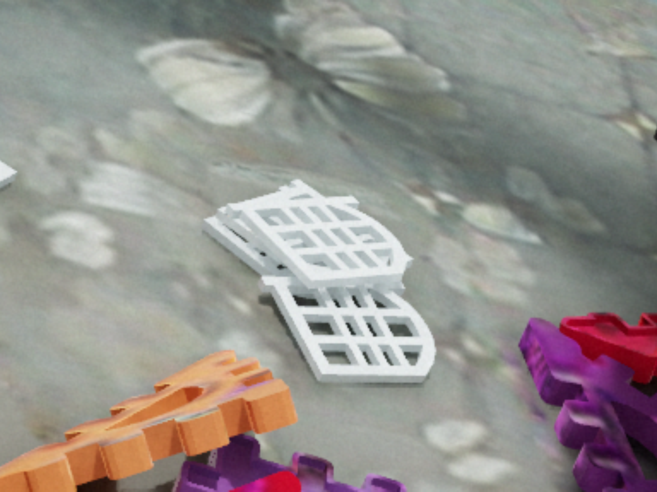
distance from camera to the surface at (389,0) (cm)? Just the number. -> 78.2
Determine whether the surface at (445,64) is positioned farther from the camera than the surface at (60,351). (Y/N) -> Y
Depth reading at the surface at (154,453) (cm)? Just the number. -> 57.4
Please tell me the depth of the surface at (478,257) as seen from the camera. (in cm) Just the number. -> 69.6
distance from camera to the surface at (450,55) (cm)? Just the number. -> 76.9
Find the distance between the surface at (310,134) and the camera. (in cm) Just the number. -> 71.6
